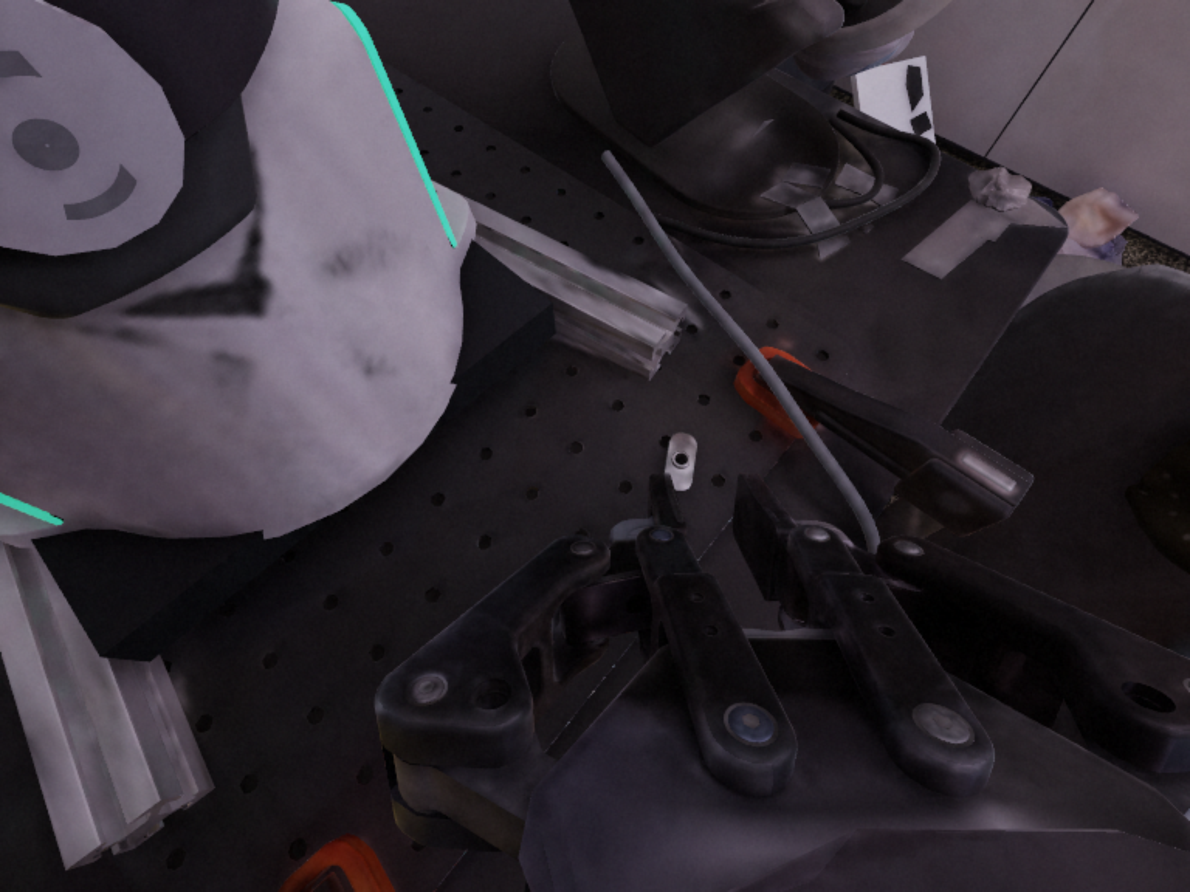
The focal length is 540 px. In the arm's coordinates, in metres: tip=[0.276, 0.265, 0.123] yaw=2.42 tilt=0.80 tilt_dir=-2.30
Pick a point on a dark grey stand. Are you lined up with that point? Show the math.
Dark grey stand: pixel (657, 81)
Spot straight below the gripper: (686, 530)
Offset right in the picture ≈ -0.005 m
Offset up in the picture ≈ 0.211 m
Picture right, in the arm's axes = (cos(yaw), sin(yaw)) = (cos(2.42), sin(2.42)) = (-0.751, 0.661)
Picture up, in the arm's axes = (-sin(yaw), cos(yaw)) = (-0.661, -0.751)
Move = offset right × picture right + offset up × picture up = -0.005 × (-0.751, 0.661) + 0.211 × (-0.661, -0.751) = (-0.136, -0.162) m
Goal = tip + move = (0.276, 0.265) + (-0.136, -0.162) = (0.140, 0.103) m
Length of the move = √((-0.136)² + (-0.162)²) = 0.212 m
Lined up (within 0.02 m)? 0.212 ≥ 0.02, so no
